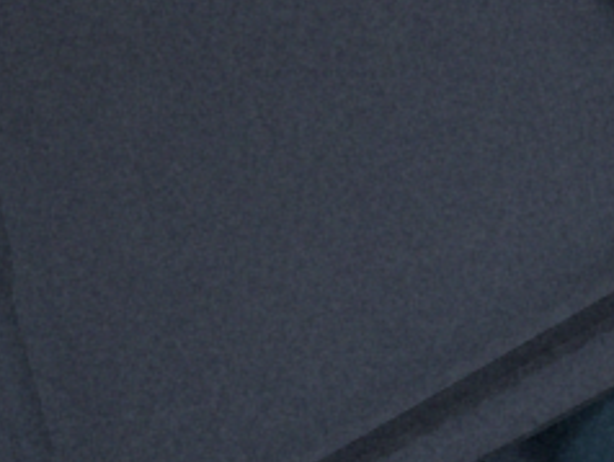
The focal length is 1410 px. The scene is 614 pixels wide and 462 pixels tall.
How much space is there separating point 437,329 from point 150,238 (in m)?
0.027

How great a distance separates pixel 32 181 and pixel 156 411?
0.081 feet

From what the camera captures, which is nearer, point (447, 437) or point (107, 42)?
point (447, 437)

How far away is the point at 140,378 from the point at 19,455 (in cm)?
1.1

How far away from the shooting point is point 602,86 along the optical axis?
0.297 ft

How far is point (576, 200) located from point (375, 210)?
0.049 ft

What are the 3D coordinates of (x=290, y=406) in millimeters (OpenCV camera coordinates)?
(-1, 12, 98)

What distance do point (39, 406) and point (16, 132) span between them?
2.4cm

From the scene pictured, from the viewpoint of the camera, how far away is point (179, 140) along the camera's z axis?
110 mm

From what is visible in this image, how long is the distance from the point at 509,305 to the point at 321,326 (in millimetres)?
14

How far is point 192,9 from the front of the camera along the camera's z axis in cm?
11.2

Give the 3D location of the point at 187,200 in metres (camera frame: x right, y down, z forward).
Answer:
(-0.009, -0.002, 0.108)

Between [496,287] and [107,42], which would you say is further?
[107,42]

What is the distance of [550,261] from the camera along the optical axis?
9.0 centimetres

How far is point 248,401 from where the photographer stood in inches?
3.95

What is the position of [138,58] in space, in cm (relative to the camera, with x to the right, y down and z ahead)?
(-1.4, -1.4, 11.4)

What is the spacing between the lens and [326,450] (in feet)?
0.303

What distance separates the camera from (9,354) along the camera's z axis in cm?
11.2

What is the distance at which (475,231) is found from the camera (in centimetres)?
9.3

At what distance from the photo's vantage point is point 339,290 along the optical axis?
98mm
